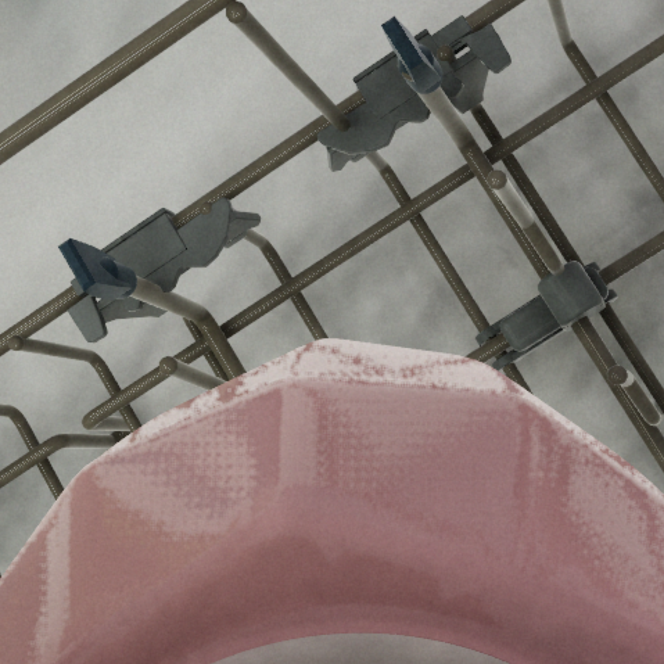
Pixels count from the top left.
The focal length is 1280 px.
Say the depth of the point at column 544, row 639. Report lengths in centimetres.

Somewhere near 8.1 centimetres.

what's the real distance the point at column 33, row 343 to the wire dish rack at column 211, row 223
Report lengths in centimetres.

Roughly 5.7 centimetres in a straight line.

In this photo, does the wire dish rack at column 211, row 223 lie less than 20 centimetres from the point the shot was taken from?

No

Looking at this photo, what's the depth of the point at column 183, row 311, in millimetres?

329 millimetres.

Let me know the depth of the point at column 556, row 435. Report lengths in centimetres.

That's 10.9 centimetres.

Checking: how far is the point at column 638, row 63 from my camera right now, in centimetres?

The camera is 33.0 centimetres from the point at column 638, row 63.

